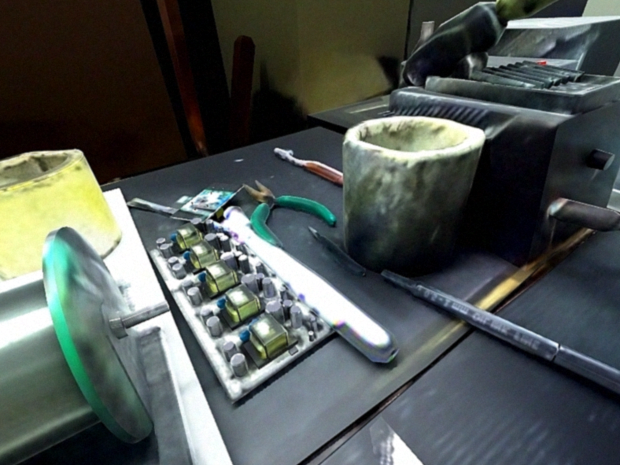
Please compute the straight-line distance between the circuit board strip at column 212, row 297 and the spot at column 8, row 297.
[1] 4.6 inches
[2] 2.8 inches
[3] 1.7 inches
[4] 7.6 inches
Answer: 1
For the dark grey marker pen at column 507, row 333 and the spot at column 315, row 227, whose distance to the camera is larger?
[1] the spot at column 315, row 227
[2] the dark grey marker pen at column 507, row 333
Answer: 1
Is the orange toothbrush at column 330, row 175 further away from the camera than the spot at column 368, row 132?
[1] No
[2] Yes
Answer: 2
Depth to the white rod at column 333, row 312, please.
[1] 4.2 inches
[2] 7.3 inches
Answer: 2
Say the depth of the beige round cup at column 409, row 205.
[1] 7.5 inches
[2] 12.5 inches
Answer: 1
